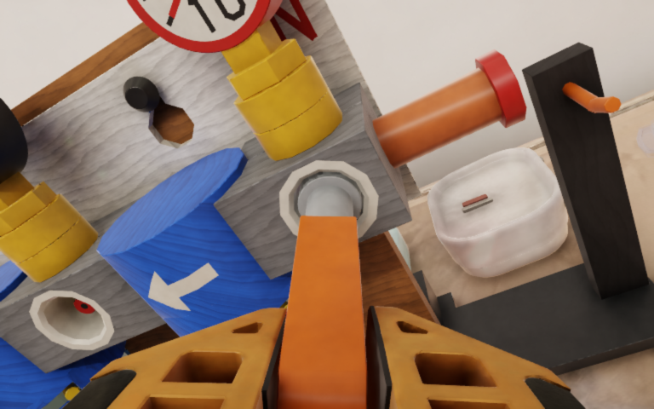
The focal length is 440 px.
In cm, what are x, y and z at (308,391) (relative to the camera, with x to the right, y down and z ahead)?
(-0.3, 2.9, 6.8)

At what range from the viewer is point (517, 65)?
42.3 cm

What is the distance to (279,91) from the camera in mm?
132

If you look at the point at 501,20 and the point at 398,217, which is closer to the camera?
the point at 398,217

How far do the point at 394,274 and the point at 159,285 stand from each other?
124mm

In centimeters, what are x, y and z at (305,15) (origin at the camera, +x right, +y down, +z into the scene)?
(-0.8, -7.1, 16.5)

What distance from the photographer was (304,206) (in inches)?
5.65

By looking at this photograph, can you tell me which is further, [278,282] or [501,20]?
[501,20]

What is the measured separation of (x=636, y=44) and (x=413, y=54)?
0.202 metres

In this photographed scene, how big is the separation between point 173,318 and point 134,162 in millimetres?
78

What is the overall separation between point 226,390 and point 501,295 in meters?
0.244

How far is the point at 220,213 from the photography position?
0.481ft

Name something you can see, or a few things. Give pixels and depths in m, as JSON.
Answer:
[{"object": "white square container", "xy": [467, 207], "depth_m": 0.308}]

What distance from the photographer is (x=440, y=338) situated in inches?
3.03

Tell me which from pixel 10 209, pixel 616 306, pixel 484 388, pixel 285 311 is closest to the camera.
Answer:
pixel 484 388

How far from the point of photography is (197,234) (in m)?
0.143

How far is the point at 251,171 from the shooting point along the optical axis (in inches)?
6.01

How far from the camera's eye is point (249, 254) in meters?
0.155
